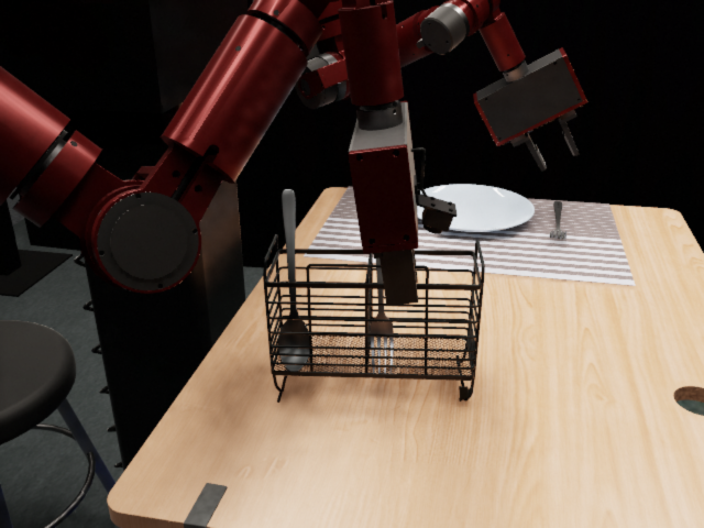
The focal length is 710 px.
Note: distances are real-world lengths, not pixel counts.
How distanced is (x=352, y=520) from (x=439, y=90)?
1.74 meters

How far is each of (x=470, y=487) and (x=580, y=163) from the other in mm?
1750

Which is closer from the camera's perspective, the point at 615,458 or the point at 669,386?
the point at 615,458

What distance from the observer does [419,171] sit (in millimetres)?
2214

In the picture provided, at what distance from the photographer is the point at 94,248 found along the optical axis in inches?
20.01

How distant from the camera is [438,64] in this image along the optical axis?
2.08 meters

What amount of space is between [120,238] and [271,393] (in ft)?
0.89

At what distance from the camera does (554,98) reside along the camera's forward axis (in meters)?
1.07

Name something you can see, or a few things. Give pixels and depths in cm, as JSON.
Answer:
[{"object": "black wire cutlery basket", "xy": [465, 389], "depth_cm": 69.2}, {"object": "spoon", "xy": [288, 197], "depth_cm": 72.7}, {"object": "stool", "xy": [24, 396], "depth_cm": 107.3}]

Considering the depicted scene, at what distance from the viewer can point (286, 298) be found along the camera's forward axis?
35.46 inches

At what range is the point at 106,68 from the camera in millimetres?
728

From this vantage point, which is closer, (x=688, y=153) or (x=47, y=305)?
(x=688, y=153)

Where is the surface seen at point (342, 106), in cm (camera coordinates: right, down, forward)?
(-2.8, -48.1, 215.8)

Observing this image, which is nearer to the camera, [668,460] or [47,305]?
[668,460]

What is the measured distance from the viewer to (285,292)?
91.7cm

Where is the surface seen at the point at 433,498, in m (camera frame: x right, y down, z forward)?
(0.068, 0.194, 0.586)

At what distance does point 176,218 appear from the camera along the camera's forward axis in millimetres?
527

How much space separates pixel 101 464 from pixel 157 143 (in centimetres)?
77.4
